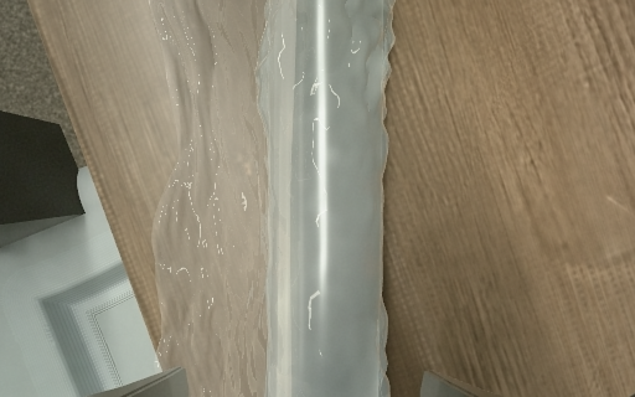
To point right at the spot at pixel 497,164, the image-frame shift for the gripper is up.
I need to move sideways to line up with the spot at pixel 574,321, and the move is 12 centimeters right.
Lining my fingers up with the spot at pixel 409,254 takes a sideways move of 4 centimeters right.
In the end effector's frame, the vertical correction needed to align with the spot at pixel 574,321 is 3 centimeters down.
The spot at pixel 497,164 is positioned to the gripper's right.
